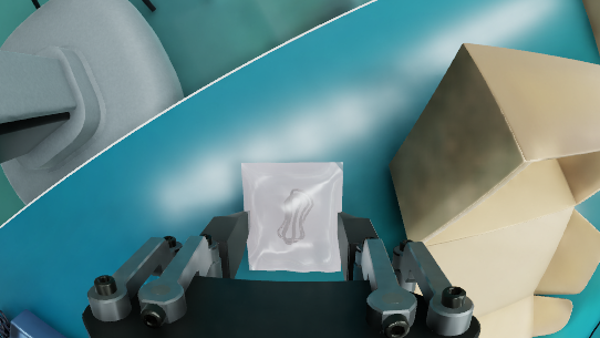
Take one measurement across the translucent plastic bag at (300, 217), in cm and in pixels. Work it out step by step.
Physical size ≈ 4.5 cm
Edges: (247, 217), (337, 217)
Size in the image = 337 - 247 = 90 px
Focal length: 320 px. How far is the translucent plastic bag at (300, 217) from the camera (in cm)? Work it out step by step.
Distance from the camera = focal length × physical size / size in the image = 320 × 4.5 / 90 = 16.0 cm
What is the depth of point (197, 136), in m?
0.178
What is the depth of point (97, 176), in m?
0.167
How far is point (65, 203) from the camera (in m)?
0.163
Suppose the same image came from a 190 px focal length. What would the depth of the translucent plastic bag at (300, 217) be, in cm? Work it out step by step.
Distance from the camera = focal length × physical size / size in the image = 190 × 4.5 / 90 = 9.5 cm
